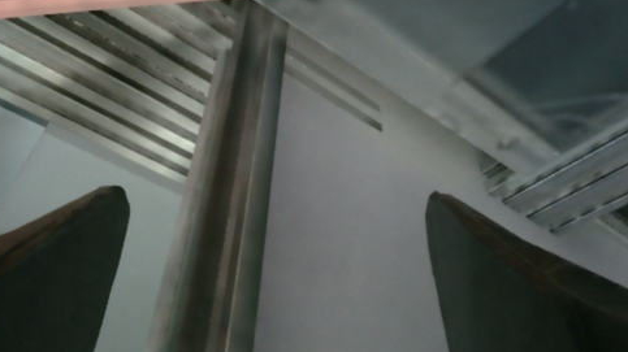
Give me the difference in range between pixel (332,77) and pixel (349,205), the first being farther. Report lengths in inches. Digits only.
2.3
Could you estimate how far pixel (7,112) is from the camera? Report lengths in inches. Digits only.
13.7
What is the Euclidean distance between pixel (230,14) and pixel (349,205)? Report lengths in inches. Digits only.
5.2
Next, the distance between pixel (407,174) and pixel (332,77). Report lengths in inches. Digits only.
3.2
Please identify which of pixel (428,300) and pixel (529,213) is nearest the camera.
pixel (428,300)
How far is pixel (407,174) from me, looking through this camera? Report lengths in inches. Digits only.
13.8
